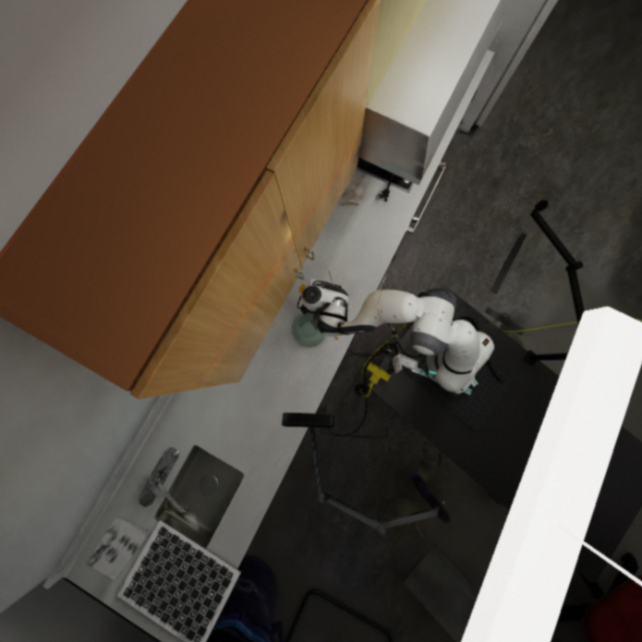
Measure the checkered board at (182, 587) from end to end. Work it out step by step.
True span: about 39.7 cm
Edge pixels: (137, 558), (220, 611)
Span in pixels = sqrt((220 - 137)^2 + (611 - 558)^2) = 98 px
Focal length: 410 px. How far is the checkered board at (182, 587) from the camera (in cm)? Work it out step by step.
Depth = focal length * true span / span in pixels = 410 * 39.7 / 98 = 166.1 cm
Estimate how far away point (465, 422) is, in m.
1.809
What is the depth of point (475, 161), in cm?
307.7
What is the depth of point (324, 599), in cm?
239.5
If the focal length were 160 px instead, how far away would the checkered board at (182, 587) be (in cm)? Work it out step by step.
Depth = focal length * true span / span in pixels = 160 * 39.7 / 98 = 64.8 cm
